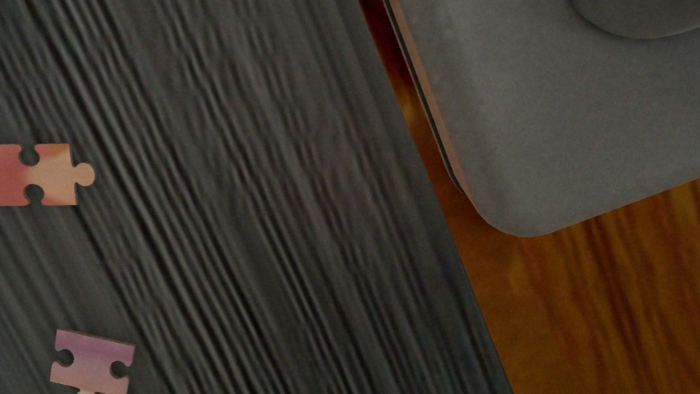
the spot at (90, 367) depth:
17.5 cm
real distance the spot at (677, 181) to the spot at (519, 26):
21.7 cm
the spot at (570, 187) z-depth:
62.7 cm
